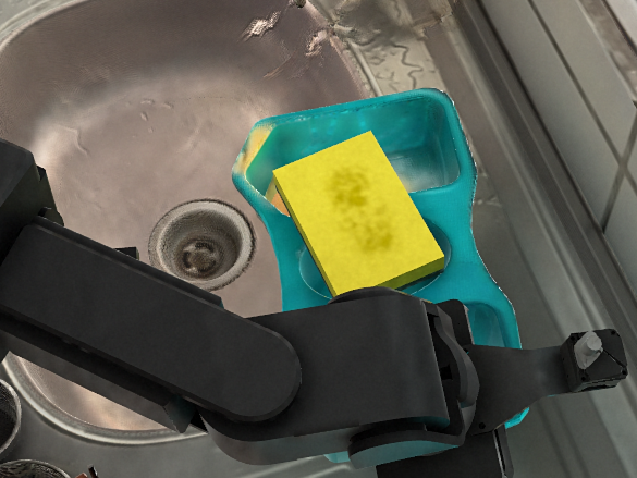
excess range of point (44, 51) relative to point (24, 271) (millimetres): 480
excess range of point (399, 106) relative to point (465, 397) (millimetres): 239
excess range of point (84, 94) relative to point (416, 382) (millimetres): 535
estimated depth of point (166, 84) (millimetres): 1065
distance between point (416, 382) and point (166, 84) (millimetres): 616
